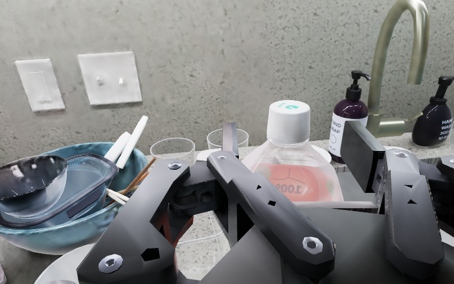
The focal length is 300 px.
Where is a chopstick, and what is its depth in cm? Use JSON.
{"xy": [134, 182], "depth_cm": 43.9}
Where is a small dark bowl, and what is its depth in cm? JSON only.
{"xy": [45, 176], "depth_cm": 50.8}
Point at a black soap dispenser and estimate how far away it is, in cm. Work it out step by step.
Position in the image: (435, 121)
Opposite edges: (425, 147), (449, 76)
Apparent span = sqrt((449 - 425)^2 + (147 - 76)^2) = 75 px
True span ≈ 17.8 cm
Distance = focal length * true span / apparent span = 300 * 17.8 / 75 = 71.2 cm
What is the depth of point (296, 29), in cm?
69.1
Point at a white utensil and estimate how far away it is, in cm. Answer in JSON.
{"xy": [113, 153], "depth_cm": 59.5}
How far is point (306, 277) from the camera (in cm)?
7.2
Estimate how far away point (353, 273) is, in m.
0.073
